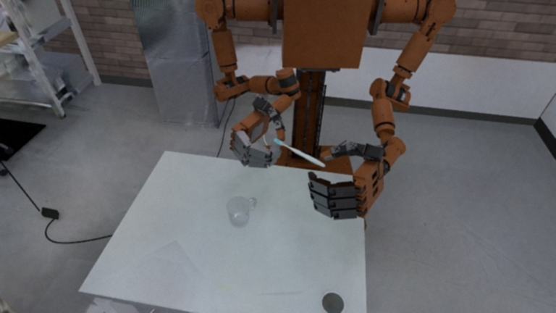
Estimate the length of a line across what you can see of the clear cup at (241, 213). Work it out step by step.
Real span ≈ 10.3 cm
Edge pixels: (241, 196), (241, 228)
Span in pixels = 228 - 196 = 32 px
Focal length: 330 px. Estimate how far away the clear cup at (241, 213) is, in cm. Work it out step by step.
Depth = focal length * real span / span in pixels = 330 * 10.3 / 32 = 106.2 cm
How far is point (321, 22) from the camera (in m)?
1.167
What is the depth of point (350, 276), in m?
1.000
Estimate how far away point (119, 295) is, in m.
0.945
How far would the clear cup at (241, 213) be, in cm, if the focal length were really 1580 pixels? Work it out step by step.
Depth = focal length * real span / span in pixels = 1580 * 10.3 / 32 = 508.6 cm
